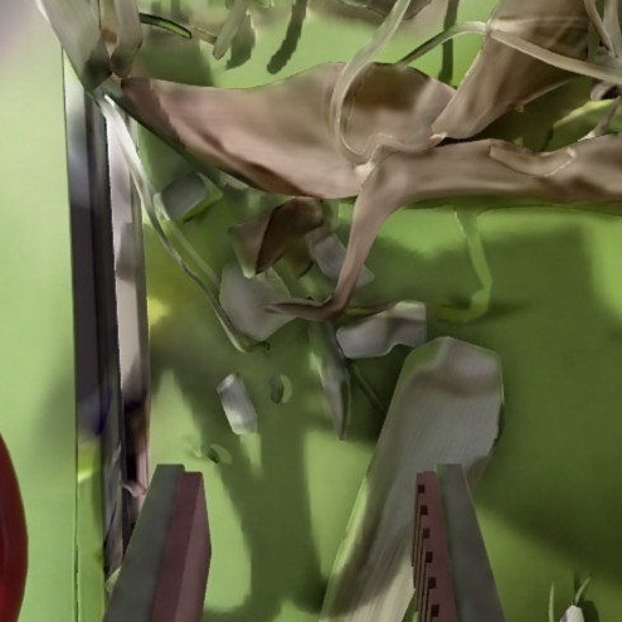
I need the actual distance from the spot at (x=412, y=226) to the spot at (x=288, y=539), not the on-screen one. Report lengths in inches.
4.6
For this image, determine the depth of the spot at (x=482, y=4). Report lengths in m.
0.287
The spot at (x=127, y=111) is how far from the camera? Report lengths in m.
0.286
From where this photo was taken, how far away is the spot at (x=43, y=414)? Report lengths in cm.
29.1
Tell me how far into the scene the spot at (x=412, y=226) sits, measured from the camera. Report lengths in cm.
28.8
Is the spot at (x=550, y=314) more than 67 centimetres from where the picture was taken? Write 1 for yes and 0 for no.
0
